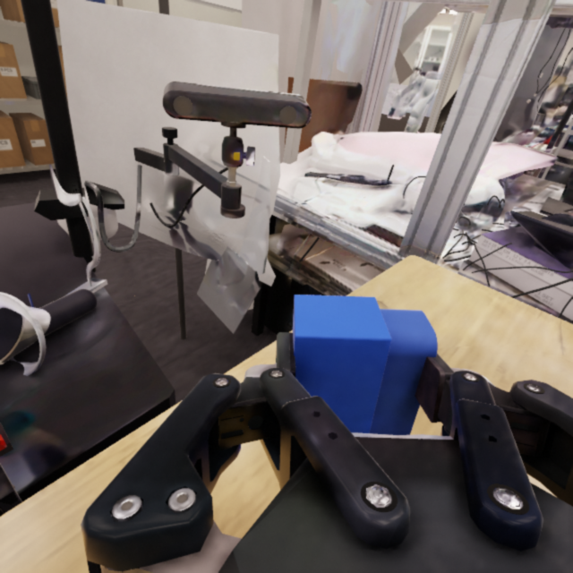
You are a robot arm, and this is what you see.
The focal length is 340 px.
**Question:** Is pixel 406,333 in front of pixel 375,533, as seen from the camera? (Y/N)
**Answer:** N.

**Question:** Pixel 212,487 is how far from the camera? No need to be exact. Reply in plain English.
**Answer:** Its depth is about 10 centimetres.

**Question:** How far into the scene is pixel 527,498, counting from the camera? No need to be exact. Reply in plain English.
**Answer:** Roughly 7 centimetres from the viewpoint.

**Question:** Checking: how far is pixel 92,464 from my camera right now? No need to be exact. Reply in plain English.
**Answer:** Depth: 25 centimetres.

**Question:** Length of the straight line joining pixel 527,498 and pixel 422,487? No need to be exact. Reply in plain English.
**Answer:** Roughly 2 centimetres in a straight line.

